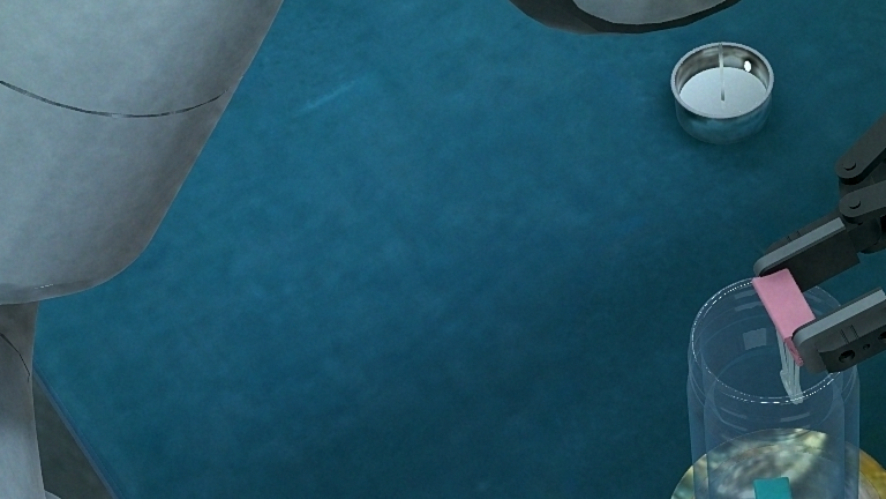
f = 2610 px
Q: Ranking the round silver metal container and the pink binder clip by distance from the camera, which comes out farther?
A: The round silver metal container.
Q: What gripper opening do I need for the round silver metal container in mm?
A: 48 millimetres.
